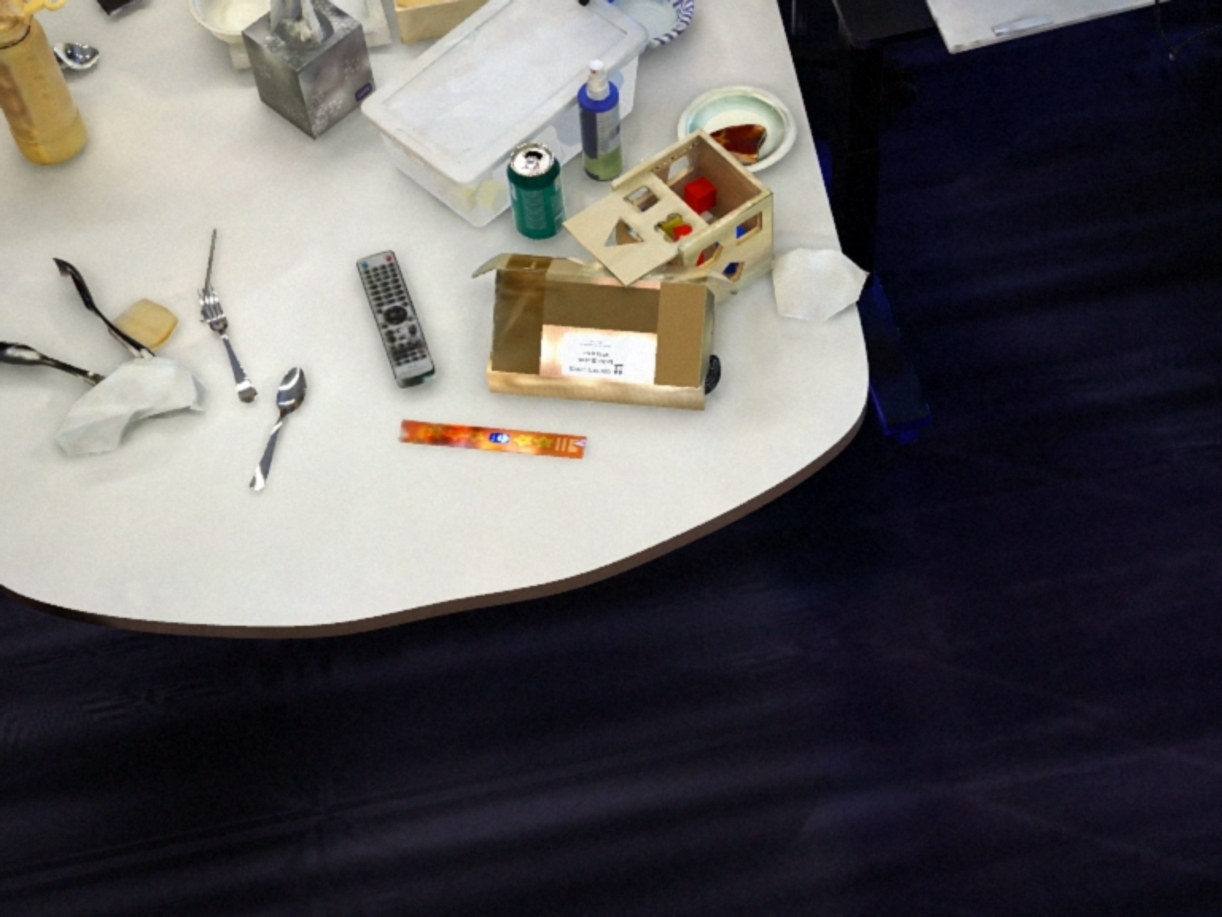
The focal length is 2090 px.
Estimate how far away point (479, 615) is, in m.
3.198
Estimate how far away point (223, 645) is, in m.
3.196
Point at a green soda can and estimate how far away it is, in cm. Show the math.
Position in the image: (530, 196)
Endpoints: (529, 143), (543, 240)
Apparent size = √((543 − 529)² + (240 − 143)²) = 98 px
Physical size ≈ 12.7 cm
Depth = focal length × physical size / apparent size = 2090 × 12.7 / 98 = 270.8 cm
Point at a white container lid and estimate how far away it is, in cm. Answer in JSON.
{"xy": [476, 91], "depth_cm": 261.5}
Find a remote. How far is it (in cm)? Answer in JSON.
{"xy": [411, 357], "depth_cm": 251.0}
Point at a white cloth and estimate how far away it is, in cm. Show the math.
Position in the image: (825, 290)
Endpoints: (773, 280), (862, 289)
Apparent size = √((862 − 773)² + (289 − 280)²) = 89 px
Physical size ≈ 10.9 cm
Depth = focal length × physical size / apparent size = 2090 × 10.9 / 89 = 256.0 cm
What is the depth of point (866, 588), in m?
3.184
